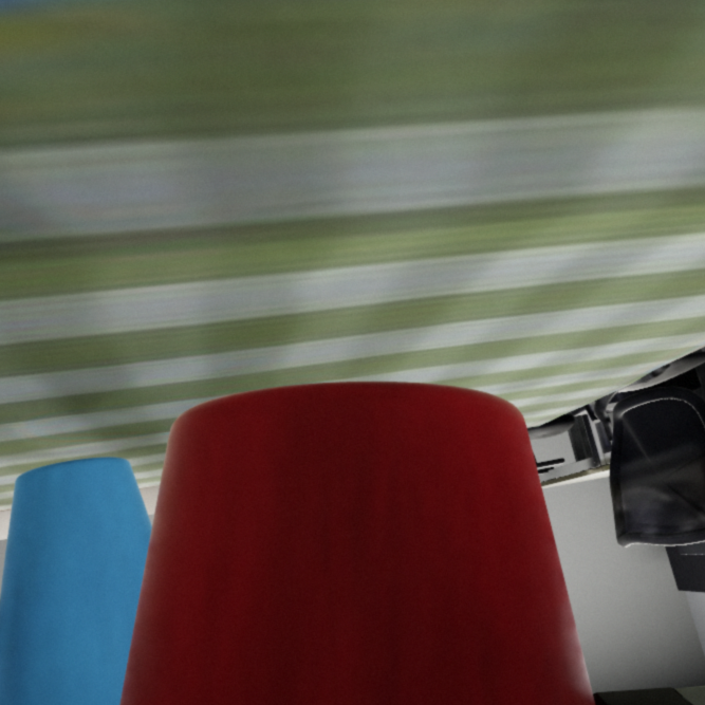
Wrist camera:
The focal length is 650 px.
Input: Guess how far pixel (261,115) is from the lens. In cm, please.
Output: Its depth is about 11.7 cm.
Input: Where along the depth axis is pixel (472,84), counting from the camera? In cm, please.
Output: Roughly 11.9 cm from the viewpoint.
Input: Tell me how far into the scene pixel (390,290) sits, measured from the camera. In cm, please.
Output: That's 21.5 cm.
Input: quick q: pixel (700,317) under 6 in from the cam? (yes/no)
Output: no
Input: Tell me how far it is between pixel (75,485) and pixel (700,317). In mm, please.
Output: Roughly 301 mm in a straight line.
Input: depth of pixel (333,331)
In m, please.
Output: Somewhere near 0.246 m.
